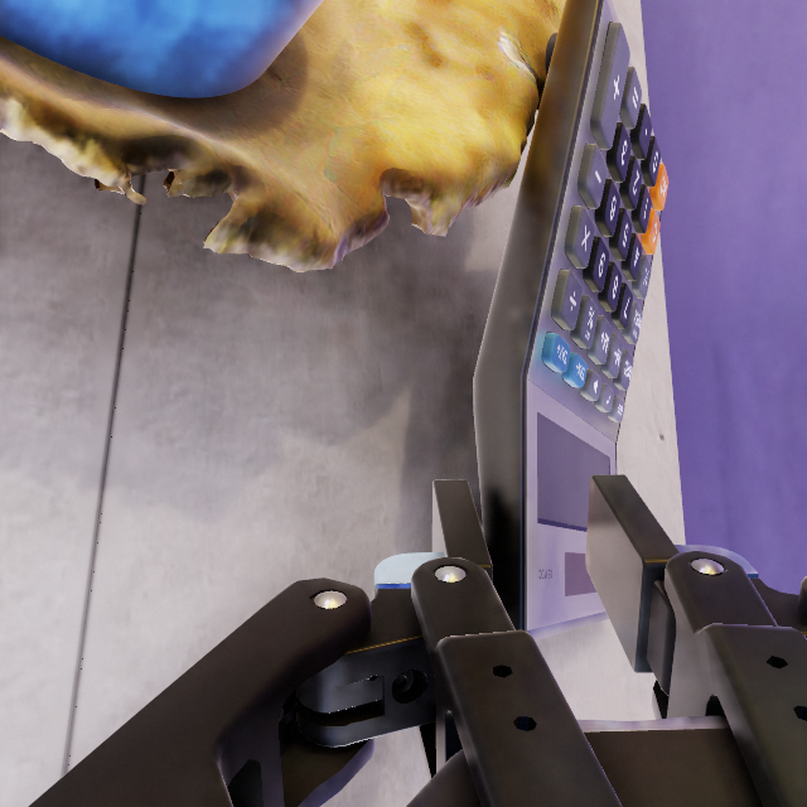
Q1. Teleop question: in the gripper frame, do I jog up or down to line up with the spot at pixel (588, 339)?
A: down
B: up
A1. B

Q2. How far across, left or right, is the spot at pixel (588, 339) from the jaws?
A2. right 0.7 in

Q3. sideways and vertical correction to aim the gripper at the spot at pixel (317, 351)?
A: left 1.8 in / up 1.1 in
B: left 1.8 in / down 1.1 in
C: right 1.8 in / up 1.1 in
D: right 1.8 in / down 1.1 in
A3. A

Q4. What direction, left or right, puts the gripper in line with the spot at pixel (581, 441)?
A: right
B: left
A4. A

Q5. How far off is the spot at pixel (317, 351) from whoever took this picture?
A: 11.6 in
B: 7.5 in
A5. B

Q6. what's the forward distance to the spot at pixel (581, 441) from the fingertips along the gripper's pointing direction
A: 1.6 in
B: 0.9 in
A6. A

